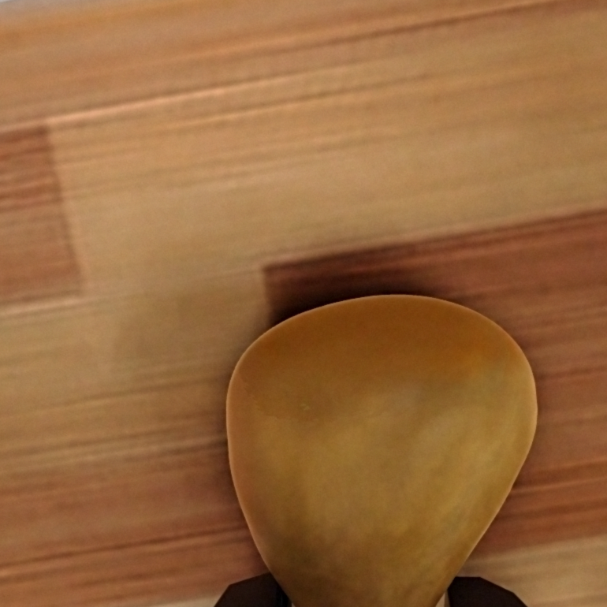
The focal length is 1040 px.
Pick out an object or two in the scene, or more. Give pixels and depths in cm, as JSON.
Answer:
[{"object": "drumstick", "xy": [415, 426], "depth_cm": 14.8}]

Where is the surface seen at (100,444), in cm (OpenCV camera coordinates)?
(-3.6, 2.5, 18.9)

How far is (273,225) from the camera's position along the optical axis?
0.584 feet

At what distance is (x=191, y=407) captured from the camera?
18.7 cm

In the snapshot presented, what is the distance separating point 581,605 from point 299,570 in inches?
2.65

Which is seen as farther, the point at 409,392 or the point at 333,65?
the point at 333,65

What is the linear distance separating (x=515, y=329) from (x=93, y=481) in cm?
8.0

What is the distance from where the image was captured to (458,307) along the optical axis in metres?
0.164

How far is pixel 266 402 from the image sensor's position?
0.505ft

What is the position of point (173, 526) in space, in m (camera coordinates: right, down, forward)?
(-0.024, 0.041, 0.193)

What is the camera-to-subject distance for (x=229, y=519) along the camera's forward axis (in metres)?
0.192

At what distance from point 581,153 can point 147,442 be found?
0.299ft

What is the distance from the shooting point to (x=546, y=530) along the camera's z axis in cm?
19.3

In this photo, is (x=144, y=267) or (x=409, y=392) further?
(x=144, y=267)

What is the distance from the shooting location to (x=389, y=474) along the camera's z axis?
0.149 m

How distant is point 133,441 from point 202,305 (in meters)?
0.028

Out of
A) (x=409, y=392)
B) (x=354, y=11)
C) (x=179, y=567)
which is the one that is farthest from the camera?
(x=179, y=567)

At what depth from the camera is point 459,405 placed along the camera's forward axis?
150mm
